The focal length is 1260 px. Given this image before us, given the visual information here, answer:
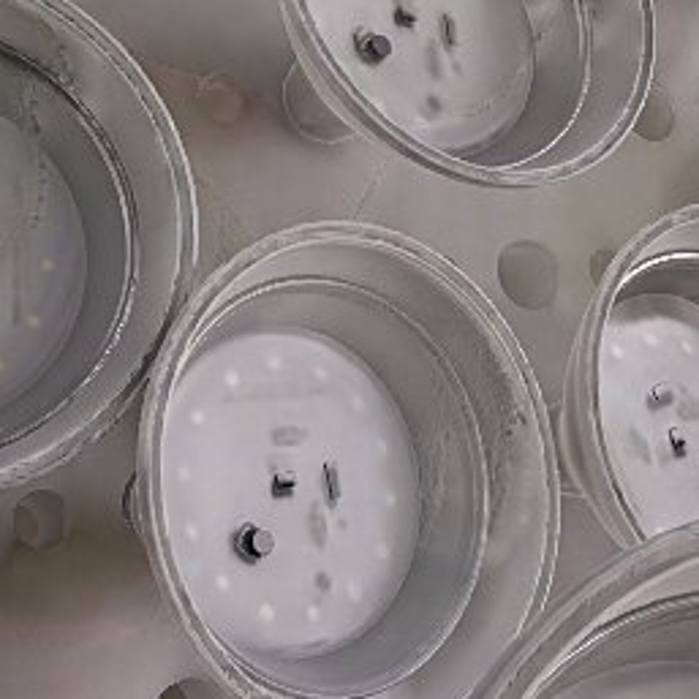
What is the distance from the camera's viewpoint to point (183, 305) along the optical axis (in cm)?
27.0

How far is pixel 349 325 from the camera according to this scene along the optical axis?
32.5cm

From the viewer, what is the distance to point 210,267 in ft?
1.246

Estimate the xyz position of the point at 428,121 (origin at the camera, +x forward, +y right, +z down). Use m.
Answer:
(0.353, 0.022, -0.064)

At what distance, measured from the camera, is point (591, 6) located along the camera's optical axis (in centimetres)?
36.8

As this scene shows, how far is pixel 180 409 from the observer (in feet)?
0.974

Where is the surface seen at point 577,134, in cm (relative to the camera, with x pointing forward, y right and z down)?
(35.1, 6.4, -6.0)

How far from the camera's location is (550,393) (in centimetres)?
42.9

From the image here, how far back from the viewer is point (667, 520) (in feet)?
1.208

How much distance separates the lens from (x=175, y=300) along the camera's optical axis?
27.4 cm

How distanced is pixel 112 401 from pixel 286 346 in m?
0.067

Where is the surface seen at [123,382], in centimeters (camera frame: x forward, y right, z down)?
(26.4, -4.7, 0.7)

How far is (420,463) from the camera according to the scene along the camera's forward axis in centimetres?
33.8
